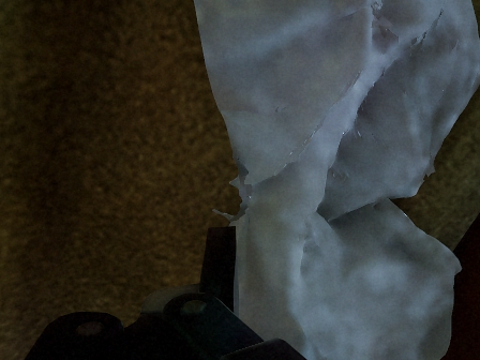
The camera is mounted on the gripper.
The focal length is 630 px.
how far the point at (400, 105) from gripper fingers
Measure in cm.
4.8
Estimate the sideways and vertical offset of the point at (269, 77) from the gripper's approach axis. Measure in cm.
left by 2.5, up by 4.3
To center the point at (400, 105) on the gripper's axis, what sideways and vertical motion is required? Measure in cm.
right by 1.5, up by 3.1
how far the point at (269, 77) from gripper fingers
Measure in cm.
5.1
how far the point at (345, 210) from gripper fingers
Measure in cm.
3.3
